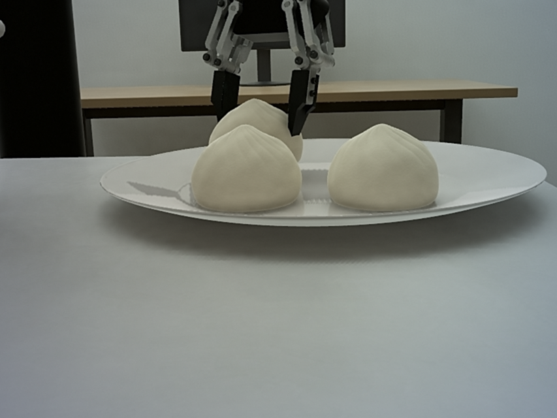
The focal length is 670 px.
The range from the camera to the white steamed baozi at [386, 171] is 41.3 centimetres.
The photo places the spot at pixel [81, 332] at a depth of 26.4 centimetres.
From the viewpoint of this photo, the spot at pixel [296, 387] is 21.7 centimetres away.
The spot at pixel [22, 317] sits 28.1 centimetres from the camera.
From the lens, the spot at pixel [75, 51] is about 103.9 centimetres away.
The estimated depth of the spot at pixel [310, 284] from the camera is 31.3 centimetres.
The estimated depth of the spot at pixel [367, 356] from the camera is 23.7 centimetres.
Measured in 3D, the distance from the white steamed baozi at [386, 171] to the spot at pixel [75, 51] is 76.5 centimetres.
